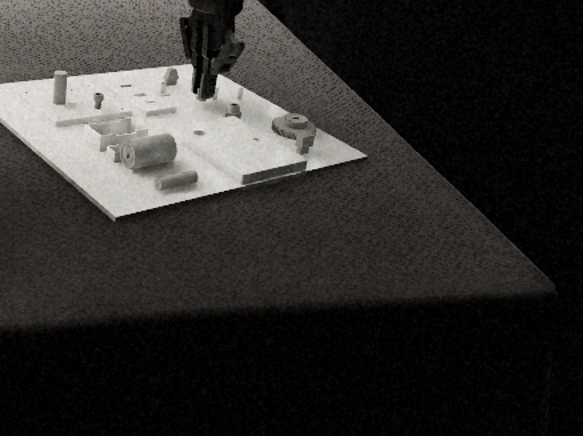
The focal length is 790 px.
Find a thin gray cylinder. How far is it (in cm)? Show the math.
Location: (176, 182)
Edge pixels: (154, 185), (197, 175)
Span in the image = sqrt((197 - 154)^2 + (185 - 175)^2) = 44 px
Real span: about 5.1 cm
Distance = focal length * real span / span in the image = 790 * 5.1 / 44 = 91.6 cm
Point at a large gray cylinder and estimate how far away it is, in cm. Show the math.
Location: (156, 144)
Edge pixels: (120, 156), (176, 145)
Span in the image = sqrt((176 - 120)^2 + (156 - 145)^2) = 57 px
Real span: about 6.5 cm
Distance = focal length * real span / span in the image = 790 * 6.5 / 57 = 90.1 cm
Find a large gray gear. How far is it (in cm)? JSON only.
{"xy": [287, 130], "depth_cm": 106.9}
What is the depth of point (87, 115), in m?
1.010
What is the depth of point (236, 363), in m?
0.713
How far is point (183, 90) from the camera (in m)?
1.175
